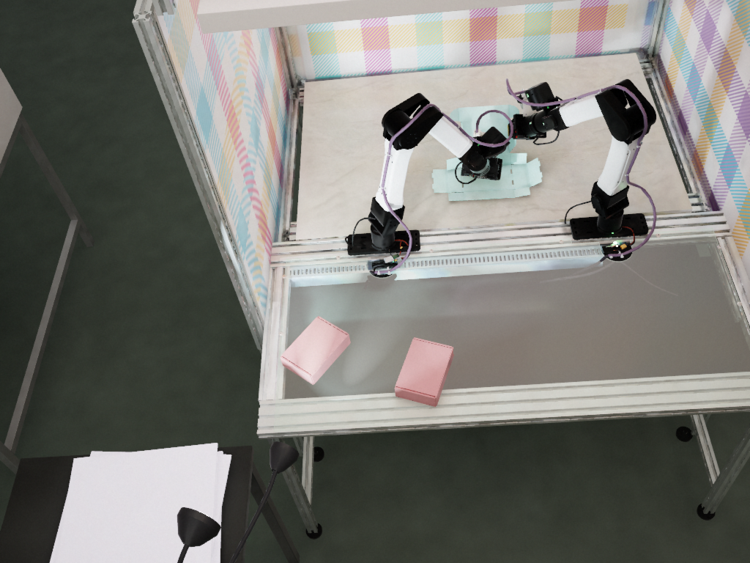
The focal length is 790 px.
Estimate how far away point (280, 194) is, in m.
2.424
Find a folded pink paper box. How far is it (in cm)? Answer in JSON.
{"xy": [309, 364], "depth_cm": 193.6}
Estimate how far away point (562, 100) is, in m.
2.009
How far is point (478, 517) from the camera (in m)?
2.485
